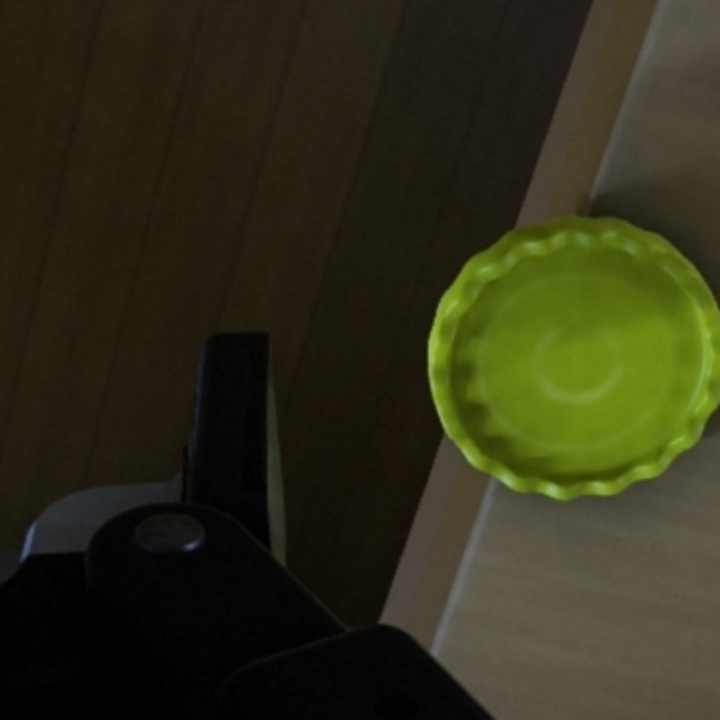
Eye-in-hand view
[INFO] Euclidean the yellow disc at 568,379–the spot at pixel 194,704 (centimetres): 8.9
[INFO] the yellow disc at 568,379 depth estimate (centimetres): 18.6
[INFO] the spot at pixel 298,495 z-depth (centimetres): 104.7
